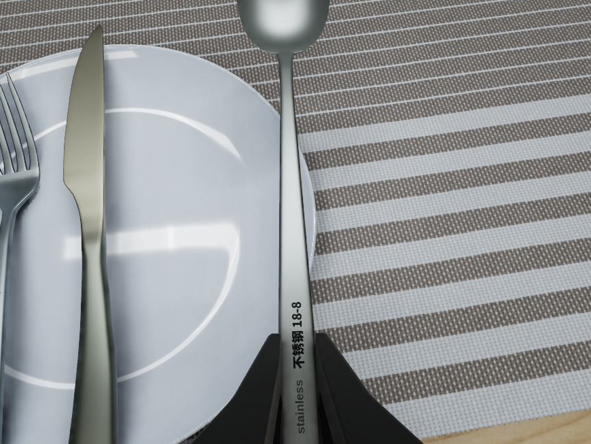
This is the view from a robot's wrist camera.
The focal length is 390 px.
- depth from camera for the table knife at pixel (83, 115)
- Roughly 18.9 cm.
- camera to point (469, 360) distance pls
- Roughly 17.0 cm.
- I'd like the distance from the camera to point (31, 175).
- Roughly 19.5 cm.
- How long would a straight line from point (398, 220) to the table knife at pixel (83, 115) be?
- Roughly 16.2 cm.
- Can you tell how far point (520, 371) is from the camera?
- Roughly 16.9 cm.
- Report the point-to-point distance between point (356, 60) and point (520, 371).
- Roughly 18.1 cm.
